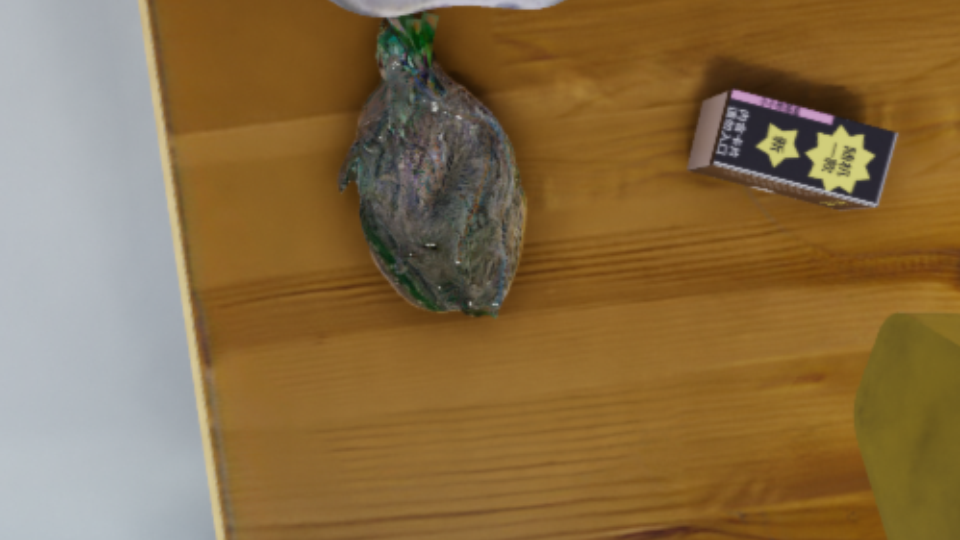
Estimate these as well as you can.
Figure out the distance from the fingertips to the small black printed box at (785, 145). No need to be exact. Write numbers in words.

twenty-four centimetres

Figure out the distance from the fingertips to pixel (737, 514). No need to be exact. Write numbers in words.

twenty-seven centimetres

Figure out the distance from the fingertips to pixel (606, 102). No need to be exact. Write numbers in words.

twenty-four centimetres

